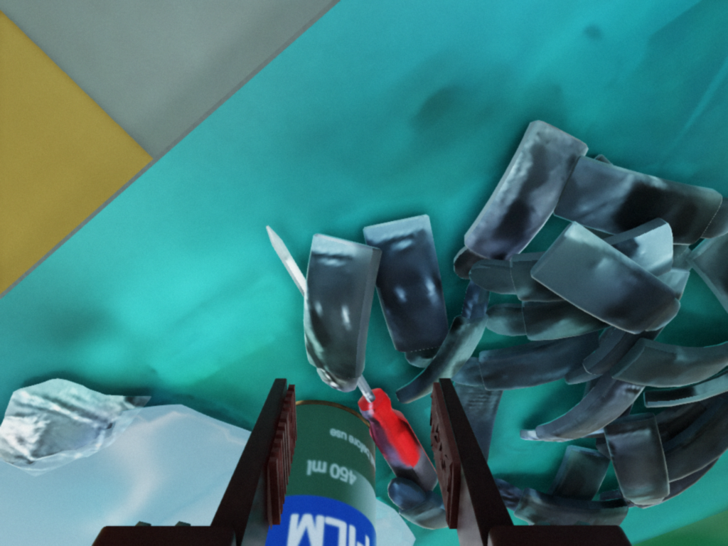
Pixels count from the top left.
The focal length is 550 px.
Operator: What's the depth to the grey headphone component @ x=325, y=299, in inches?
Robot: Approximately 9.2 inches.
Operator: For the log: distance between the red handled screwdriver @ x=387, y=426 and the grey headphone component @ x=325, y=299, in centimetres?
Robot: Approximately 8.7 centimetres.
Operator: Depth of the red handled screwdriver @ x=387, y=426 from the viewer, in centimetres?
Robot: Approximately 28.1 centimetres.
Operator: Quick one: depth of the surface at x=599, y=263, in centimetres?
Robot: Approximately 19.9 centimetres.
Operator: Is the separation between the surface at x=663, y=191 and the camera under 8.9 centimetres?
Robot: No.
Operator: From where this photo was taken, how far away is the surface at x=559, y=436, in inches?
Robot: Approximately 10.7 inches.
